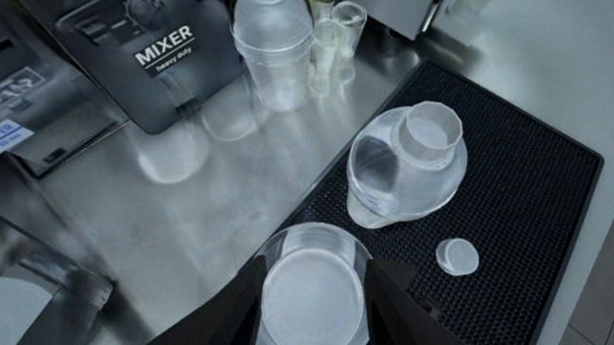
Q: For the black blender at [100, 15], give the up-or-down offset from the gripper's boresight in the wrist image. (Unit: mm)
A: 114 mm up
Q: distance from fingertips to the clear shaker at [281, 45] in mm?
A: about 246 mm
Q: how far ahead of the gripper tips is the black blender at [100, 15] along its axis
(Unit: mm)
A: about 207 mm
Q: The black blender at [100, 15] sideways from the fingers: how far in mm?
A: 213 mm to the left
